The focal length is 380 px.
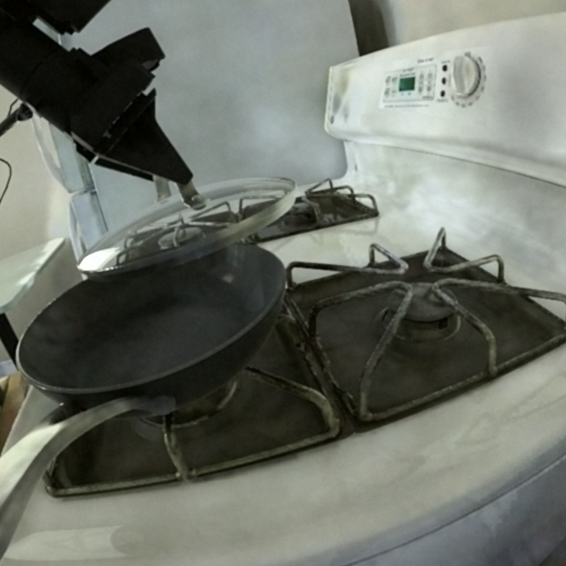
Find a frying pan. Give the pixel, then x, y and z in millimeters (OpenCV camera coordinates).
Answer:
[101,369], at (-139, 66, 260)

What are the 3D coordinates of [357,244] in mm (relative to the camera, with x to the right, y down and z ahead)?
(102, -52, 507)

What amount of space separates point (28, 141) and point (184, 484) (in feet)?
6.59

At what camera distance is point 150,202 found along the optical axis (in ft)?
2.66

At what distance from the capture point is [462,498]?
0.16 m

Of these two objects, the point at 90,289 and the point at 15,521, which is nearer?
the point at 15,521

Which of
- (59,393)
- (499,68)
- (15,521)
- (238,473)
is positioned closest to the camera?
(15,521)

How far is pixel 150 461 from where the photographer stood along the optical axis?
0.25m

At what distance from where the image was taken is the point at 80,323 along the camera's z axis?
300 mm

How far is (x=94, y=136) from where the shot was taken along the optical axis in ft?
0.64

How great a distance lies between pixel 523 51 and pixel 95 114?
1.281ft

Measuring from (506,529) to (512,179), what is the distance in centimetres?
37.0

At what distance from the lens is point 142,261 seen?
232 mm

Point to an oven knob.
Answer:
(461, 65)

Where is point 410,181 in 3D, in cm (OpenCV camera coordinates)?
(22.5, -17.9, 62.1)

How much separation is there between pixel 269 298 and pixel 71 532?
0.22 metres

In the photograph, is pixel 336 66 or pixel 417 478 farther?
pixel 336 66

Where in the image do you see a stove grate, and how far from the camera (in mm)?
[362,393], 223 mm

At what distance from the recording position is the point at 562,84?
9.55 inches

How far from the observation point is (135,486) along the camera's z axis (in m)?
0.20
